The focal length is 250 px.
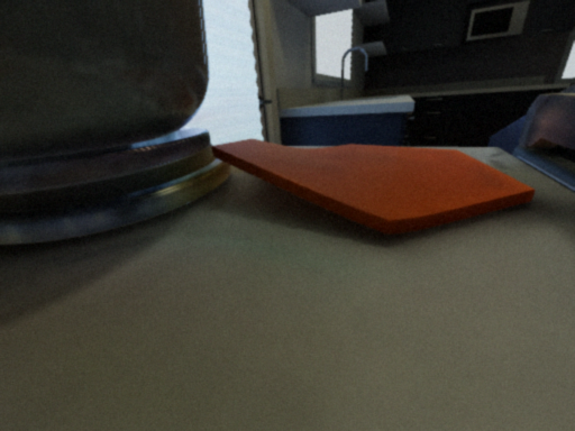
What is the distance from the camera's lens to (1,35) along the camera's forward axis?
70mm

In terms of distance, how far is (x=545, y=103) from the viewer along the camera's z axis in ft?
0.55

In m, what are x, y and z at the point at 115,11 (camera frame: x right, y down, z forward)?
(-0.059, -0.069, 0.086)

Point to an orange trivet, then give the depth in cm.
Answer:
(409, 177), 14.8 cm

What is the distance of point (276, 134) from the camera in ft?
4.46

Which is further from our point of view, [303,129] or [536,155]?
[303,129]

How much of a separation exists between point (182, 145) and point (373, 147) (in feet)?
0.57

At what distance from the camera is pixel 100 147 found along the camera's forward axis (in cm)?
11.4

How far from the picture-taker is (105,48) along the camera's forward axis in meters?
0.09

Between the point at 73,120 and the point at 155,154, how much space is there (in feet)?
0.10

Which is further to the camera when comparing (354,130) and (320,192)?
(354,130)

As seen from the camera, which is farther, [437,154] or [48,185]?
[437,154]

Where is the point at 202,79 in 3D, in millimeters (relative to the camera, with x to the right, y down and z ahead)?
(-46, -74, 136)

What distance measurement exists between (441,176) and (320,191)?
82 millimetres

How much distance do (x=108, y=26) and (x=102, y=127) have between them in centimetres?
3.6

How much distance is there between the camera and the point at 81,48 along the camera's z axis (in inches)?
3.22

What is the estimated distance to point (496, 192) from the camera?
0.391 ft

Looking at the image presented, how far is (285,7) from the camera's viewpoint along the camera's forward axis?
49.70 inches
